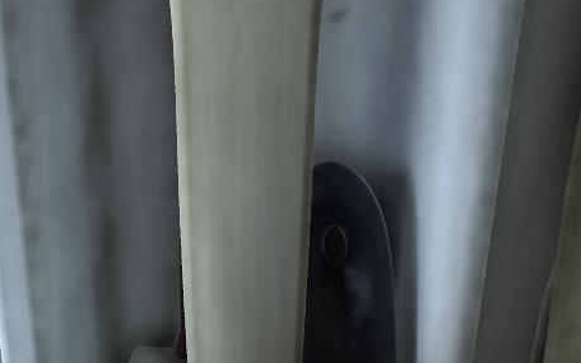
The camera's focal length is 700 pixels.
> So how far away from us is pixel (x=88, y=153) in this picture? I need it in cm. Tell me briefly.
Around 17.1 cm.
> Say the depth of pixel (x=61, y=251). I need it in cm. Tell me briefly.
Estimated at 15.5 cm.
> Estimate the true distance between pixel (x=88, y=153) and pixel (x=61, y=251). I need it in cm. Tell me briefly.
Close to 2.8 cm.
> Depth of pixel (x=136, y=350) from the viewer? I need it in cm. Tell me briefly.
About 18.4 cm from the camera.
